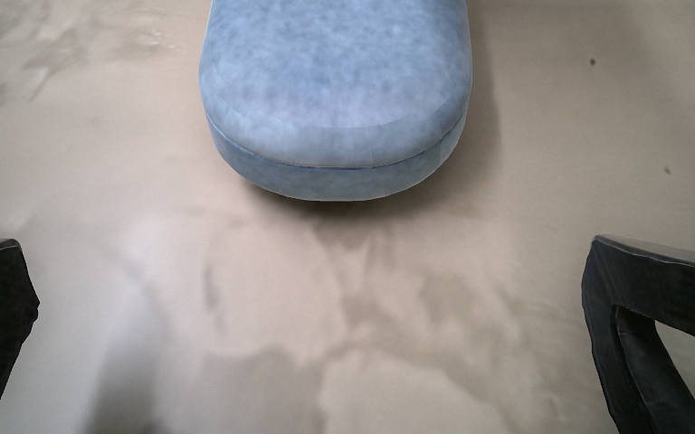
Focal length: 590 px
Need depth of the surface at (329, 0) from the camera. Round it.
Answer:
0.13 m
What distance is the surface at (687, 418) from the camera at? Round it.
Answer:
0.08 m
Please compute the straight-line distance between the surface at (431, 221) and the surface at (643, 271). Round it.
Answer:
0.06 m
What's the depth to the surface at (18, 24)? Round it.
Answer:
0.18 m
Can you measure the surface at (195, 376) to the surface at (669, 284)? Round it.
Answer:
0.09 m
